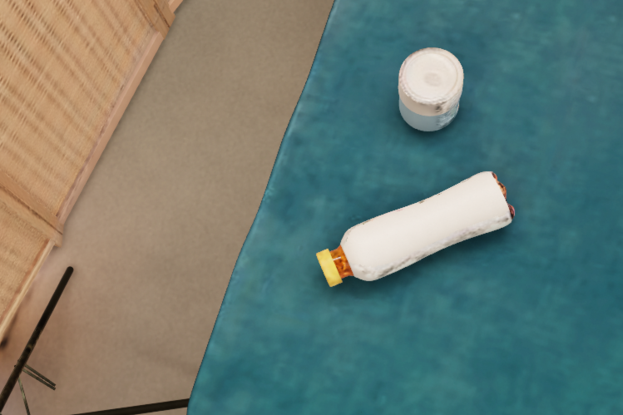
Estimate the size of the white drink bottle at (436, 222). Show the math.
Real span ≈ 20.2 cm
Edge pixels: (335, 265), (506, 193)
Apparent span = sqrt((506 - 335)^2 + (265 - 193)^2) = 186 px
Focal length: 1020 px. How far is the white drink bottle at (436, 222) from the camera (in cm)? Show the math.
Depth = focal length * real span / apparent span = 1020 * 20.2 / 186 = 110.8 cm
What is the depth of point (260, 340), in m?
1.171
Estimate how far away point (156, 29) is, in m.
2.168
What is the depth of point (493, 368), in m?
1.100
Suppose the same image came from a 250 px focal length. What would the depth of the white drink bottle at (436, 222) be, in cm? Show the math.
Depth = focal length * real span / apparent span = 250 * 20.2 / 186 = 27.2 cm
